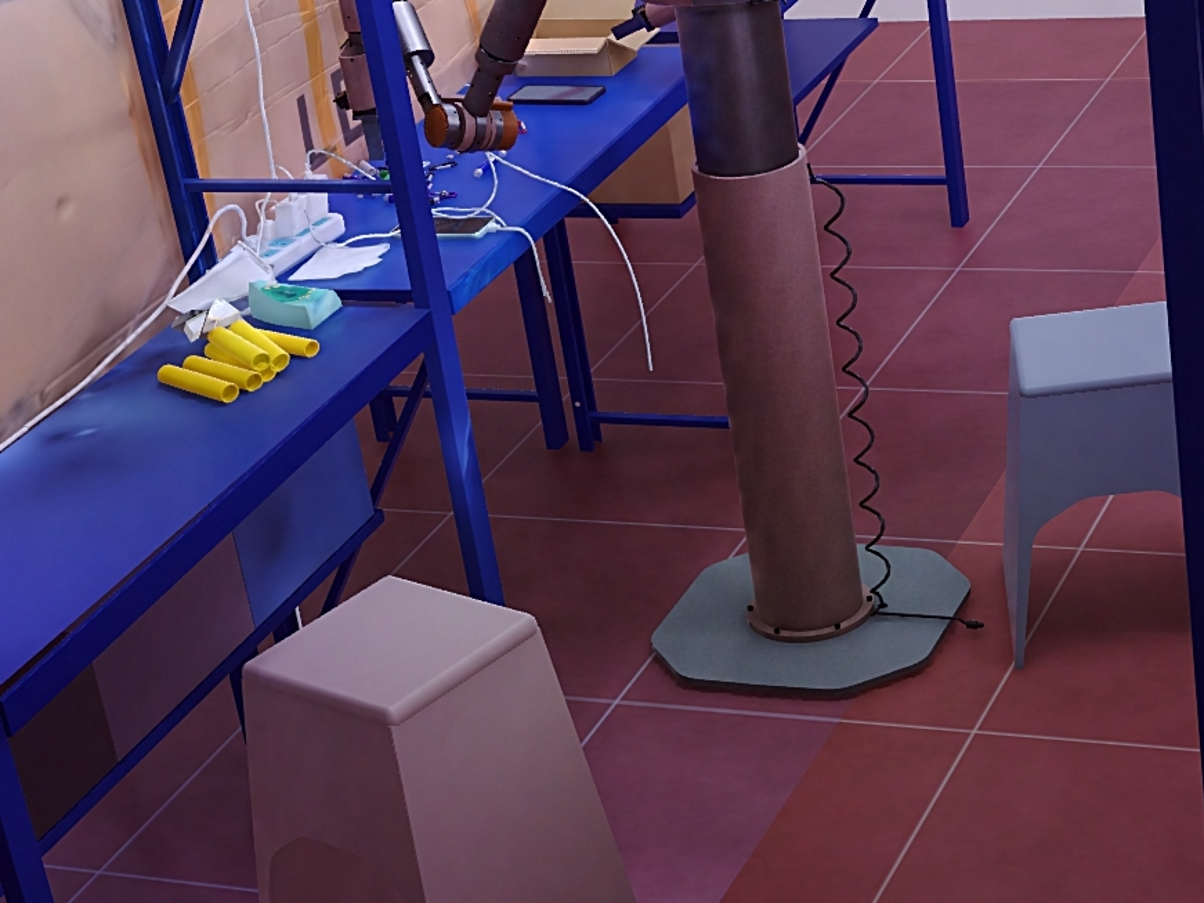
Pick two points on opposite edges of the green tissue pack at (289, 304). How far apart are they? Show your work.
True size ~ 12.5 cm
Opposite edges: (249, 299), (334, 311)
Size in pixels = sqrt((334 - 249)**2 + (311 - 299)**2) = 86 px
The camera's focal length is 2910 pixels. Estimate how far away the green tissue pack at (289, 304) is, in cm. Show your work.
Depth = focal length * true size / size in pixels = 2910 * 12.5 / 86 = 423.0 cm
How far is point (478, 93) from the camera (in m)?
4.07
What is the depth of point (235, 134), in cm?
436.1
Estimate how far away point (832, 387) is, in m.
4.58
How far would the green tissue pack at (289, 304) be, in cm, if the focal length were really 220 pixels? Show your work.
Depth = focal length * true size / size in pixels = 220 * 12.5 / 86 = 32.0 cm
